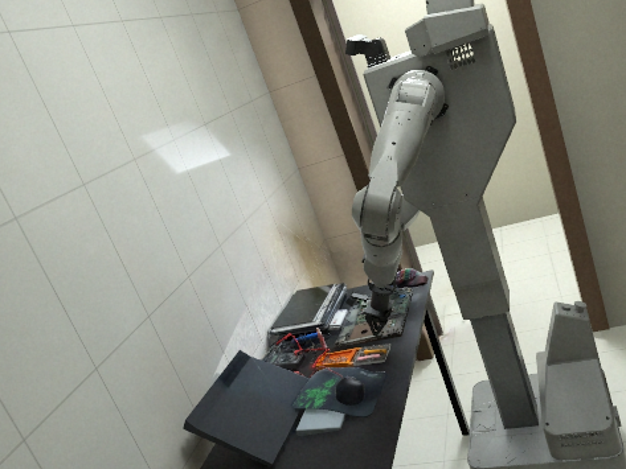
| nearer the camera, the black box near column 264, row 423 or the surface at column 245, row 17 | the black box near column 264, row 423 |
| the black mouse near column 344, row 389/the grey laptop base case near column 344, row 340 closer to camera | the black mouse |
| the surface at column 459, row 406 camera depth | 251cm |
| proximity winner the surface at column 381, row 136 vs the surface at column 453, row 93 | the surface at column 381, row 136 |
